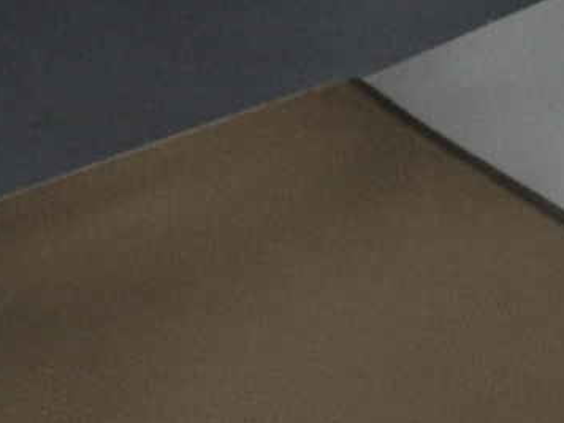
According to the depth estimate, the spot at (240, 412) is 485 millimetres from the camera.
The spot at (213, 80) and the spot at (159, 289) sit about 1851 millimetres from each other.
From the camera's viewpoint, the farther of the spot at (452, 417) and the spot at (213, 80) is the spot at (213, 80).
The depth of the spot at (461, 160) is 660 millimetres.
